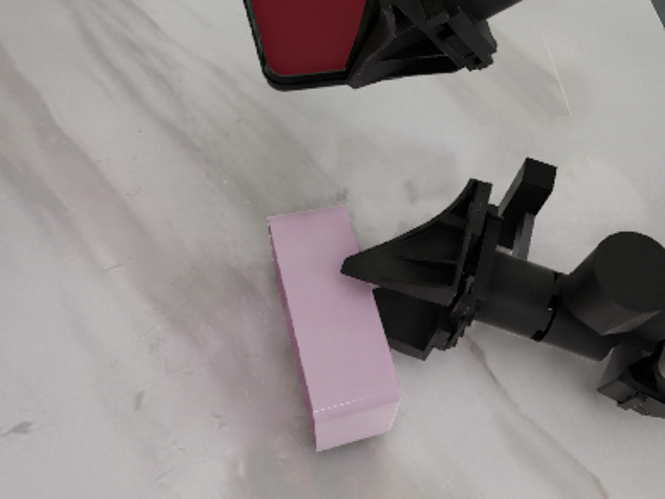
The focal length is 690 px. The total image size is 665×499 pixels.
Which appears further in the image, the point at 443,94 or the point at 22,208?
the point at 443,94

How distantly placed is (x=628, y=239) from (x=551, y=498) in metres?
0.213

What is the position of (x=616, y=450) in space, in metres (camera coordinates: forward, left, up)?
(0.544, -0.224, -0.158)

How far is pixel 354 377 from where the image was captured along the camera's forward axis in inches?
18.34

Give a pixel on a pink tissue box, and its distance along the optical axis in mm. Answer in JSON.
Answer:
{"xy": [352, 365], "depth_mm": 470}

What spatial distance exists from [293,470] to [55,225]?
0.321 m

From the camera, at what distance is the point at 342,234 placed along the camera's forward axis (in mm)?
519

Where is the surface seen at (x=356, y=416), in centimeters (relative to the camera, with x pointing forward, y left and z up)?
(47.5, -1.6, -11.4)

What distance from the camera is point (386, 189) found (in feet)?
2.175

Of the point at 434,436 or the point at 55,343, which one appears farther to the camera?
the point at 55,343

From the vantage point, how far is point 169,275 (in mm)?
627

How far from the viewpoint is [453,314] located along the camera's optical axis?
1.631 feet

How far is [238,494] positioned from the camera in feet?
1.762

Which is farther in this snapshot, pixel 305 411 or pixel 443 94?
pixel 443 94

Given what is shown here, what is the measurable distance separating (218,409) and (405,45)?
324 mm

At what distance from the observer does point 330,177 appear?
67.1 cm

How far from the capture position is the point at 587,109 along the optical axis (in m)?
0.701

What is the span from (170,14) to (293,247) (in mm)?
404
